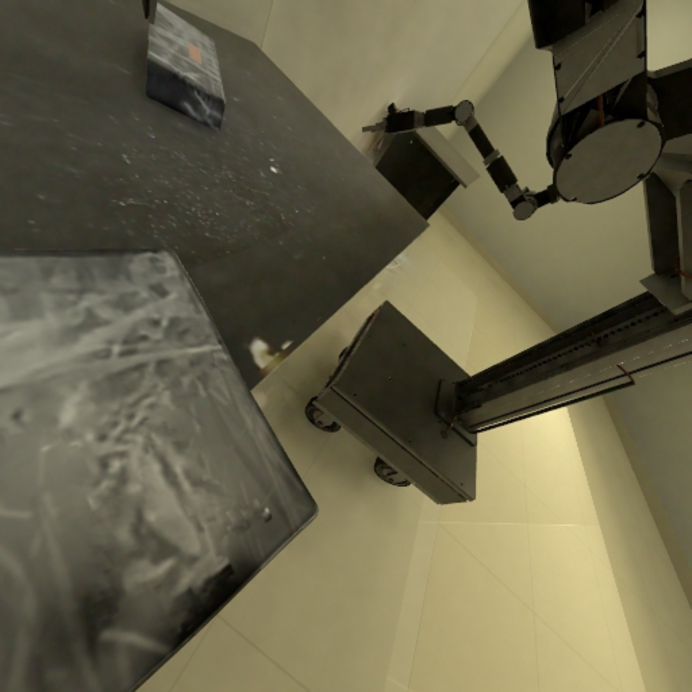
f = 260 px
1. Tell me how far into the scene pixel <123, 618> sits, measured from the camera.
0.080 meters.
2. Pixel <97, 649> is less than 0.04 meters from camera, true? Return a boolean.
False
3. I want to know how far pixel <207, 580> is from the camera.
0.094 meters.
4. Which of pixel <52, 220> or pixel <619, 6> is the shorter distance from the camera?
Pixel <619, 6>.
